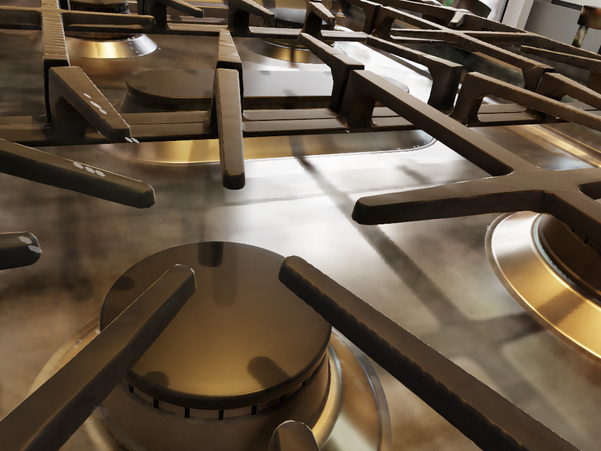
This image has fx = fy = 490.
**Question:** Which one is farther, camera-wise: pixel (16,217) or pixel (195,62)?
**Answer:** pixel (195,62)

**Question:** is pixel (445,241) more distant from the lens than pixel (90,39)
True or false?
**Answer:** false

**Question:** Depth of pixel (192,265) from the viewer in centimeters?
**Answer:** approximately 15.8 cm

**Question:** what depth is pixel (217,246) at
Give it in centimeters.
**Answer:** approximately 16.9 cm

